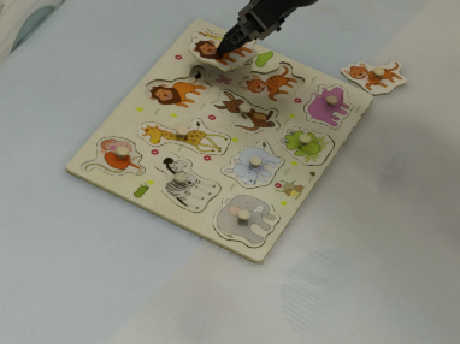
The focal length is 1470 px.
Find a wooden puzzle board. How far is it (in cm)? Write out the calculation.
Location: (190, 82)
Opposite edges: (131, 91), (317, 181)
Size in the image = √((317 - 131)² + (181 - 91)²) = 207 px
Real size ≈ 21.8 cm
Distance = focal length × real size / size in the image = 1470 × 21.8 / 207 = 154.8 cm
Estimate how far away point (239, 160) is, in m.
1.471
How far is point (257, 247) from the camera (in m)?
1.394
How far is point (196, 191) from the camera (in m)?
1.431
